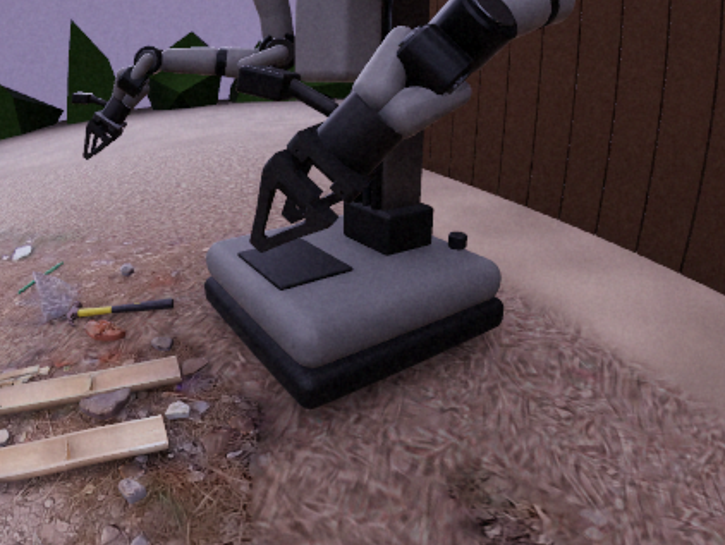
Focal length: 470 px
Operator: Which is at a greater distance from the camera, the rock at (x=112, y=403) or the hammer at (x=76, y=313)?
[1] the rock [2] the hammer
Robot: 2
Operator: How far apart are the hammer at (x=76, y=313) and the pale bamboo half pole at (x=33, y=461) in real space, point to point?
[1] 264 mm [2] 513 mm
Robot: 2
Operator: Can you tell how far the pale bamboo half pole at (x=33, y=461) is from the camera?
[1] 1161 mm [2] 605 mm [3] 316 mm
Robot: 2
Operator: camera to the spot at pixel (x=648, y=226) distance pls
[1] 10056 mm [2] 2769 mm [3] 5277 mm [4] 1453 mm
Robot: 4
